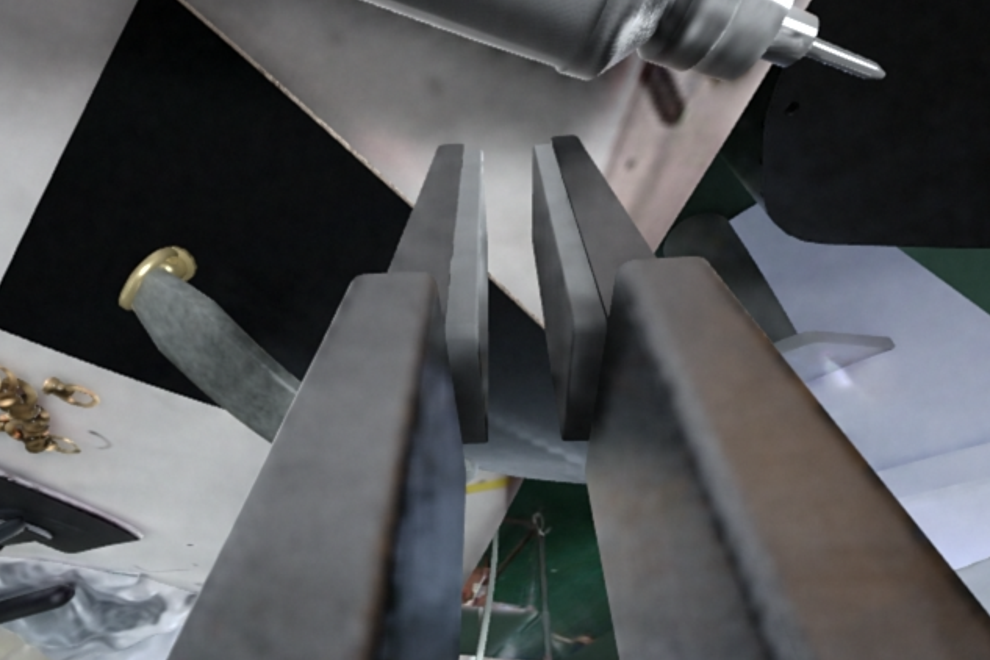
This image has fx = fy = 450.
Q1. how far left or right do the fingers have to go to be in line with the gold ring fitting at (180, 263)
A1. Roughly 0.091 m to the left.

Q2. i need the depth for the gold ring fitting at (180, 263)
A2. I'd estimate 0.130 m.

Q3. From this vantage point, how far off is the point at (58, 196)?
A3. Estimated at 0.125 m.

